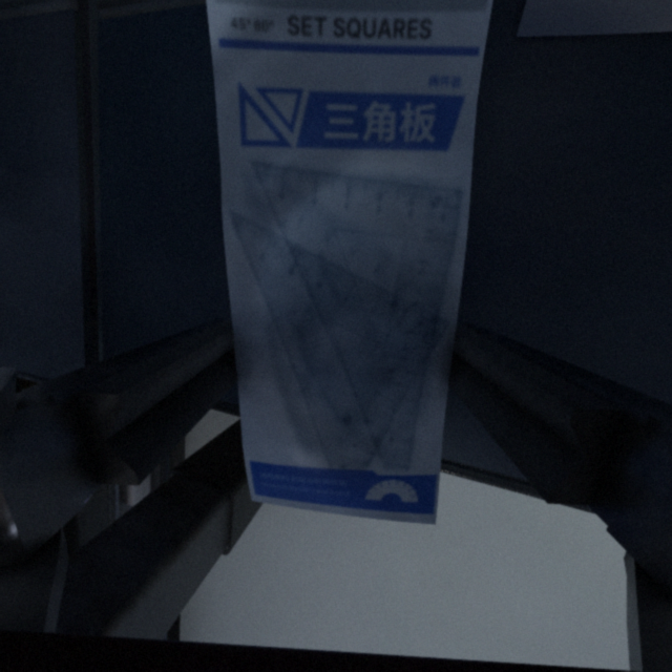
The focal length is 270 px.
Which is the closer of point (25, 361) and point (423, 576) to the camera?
point (25, 361)

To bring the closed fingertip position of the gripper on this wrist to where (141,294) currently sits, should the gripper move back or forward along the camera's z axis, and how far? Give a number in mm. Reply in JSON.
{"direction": "forward", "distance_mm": 105}

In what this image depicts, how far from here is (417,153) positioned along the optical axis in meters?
0.080

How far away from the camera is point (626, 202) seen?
0.138 metres

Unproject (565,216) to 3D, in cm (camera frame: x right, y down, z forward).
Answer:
(12.5, -6.5, 14.5)

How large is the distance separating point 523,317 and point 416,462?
114 mm

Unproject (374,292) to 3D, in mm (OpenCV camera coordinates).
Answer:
(13, -15, 89)

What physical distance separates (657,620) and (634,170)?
0.634 ft

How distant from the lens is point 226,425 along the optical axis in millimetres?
1482

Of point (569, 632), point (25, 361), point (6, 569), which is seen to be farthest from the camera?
point (569, 632)

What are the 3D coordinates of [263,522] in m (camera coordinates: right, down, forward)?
(-0.416, 1.062, 1.513)

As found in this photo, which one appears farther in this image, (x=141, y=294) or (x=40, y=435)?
(x=141, y=294)

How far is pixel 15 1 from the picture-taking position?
205mm

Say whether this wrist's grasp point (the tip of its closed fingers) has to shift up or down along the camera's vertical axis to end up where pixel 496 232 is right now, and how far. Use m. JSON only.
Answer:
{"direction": "up", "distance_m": 0.061}

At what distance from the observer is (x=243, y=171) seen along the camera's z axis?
0.080m

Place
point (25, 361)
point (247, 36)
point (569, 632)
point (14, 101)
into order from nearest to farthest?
point (247, 36), point (14, 101), point (25, 361), point (569, 632)

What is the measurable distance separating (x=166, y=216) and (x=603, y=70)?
0.918 ft

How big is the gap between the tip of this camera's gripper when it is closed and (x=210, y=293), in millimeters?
138

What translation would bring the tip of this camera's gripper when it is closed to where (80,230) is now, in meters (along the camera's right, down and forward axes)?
(-0.214, -0.088, 0.101)

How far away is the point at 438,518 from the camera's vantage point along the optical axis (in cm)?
126.2

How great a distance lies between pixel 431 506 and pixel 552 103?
0.682ft

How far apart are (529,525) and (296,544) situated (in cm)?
116.2

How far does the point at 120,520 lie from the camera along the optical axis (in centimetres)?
44.3

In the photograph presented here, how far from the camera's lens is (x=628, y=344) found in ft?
0.476

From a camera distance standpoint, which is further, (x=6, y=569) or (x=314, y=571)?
(x=314, y=571)

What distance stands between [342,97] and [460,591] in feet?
6.166

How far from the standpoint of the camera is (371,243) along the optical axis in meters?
0.085
